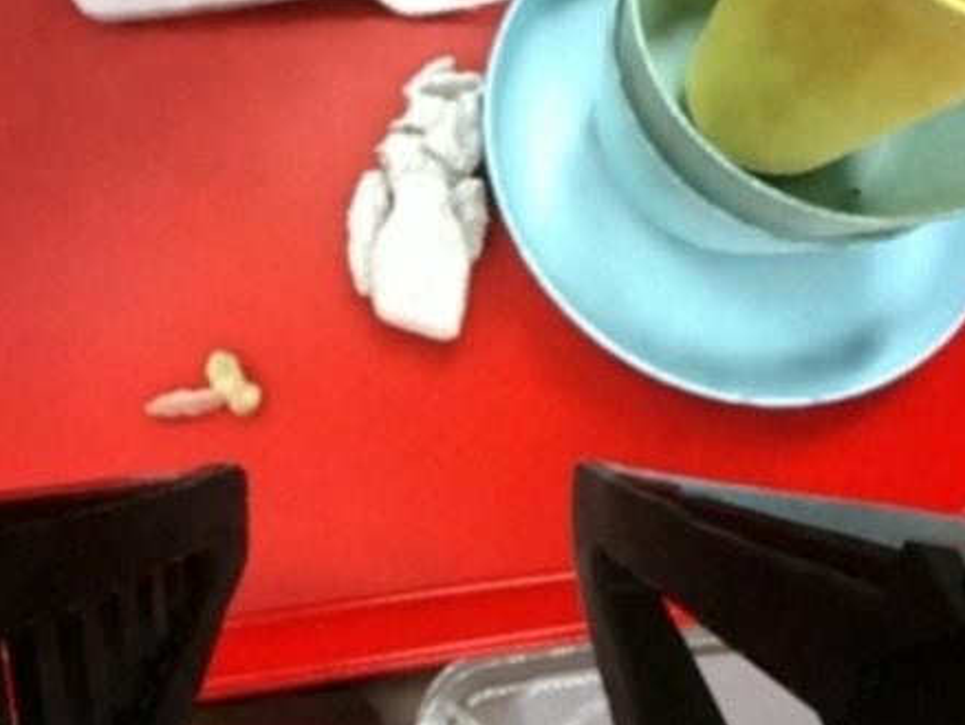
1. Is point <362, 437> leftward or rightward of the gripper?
left
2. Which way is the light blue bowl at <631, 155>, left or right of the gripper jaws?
right
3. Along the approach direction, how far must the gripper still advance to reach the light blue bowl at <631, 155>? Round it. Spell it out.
four inches
